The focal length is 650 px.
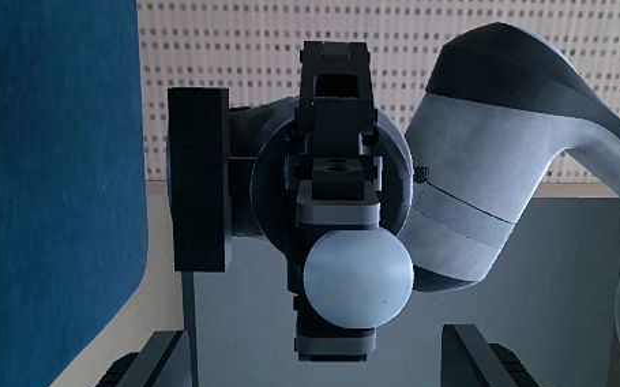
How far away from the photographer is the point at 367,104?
0.21 m

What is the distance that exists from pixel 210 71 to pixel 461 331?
104.2 centimetres

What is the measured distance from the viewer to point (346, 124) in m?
0.21

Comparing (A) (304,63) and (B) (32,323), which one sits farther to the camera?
(B) (32,323)

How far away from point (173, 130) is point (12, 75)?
10.30 inches

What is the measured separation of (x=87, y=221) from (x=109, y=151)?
0.10m

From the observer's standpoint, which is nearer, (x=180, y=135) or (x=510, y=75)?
(x=180, y=135)

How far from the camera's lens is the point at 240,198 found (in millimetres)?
348

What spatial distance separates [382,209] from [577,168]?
40.27 inches

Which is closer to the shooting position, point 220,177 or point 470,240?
point 220,177

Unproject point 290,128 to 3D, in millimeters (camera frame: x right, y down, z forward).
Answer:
(-8, -29, 296)

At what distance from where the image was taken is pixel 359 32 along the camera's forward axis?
1095mm

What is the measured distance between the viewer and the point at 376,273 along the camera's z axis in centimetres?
16.9

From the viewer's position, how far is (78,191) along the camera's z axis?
25.16 inches

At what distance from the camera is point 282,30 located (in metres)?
1.10

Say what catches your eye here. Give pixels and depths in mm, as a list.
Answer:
- white disc [361,274]: 169 mm

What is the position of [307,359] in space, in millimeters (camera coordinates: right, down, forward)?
(-1, 58, 223)

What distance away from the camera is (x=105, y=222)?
2.346 feet
